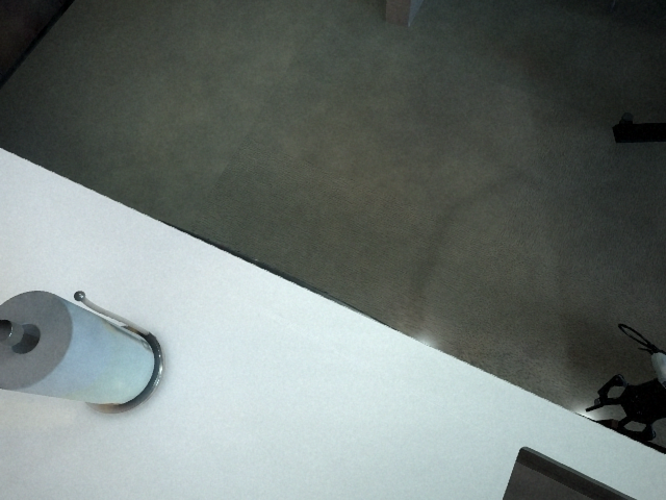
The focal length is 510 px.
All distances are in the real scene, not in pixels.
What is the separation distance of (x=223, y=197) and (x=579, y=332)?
55.88 inches

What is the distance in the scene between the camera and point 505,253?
189.2 cm

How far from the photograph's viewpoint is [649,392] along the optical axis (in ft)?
3.337

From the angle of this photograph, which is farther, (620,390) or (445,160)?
(445,160)

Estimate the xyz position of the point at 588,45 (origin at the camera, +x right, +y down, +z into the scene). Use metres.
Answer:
(1.106, -0.886, 2.202)

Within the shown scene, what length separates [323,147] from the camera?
6.888 ft

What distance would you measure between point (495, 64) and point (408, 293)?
43.43 inches

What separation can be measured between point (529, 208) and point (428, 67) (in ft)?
2.516

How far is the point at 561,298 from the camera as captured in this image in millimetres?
1820

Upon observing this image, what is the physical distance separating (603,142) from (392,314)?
1.105 metres

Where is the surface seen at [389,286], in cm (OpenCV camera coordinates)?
(20.9, 13.6, 187.3)

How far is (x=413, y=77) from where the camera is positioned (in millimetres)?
2196

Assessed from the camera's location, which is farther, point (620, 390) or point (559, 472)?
point (620, 390)

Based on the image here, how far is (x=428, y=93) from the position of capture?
216.3cm

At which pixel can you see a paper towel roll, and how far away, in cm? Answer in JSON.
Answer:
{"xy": [137, 399], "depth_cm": 91.8}

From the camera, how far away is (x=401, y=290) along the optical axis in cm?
186.6

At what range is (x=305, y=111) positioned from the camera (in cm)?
216.6
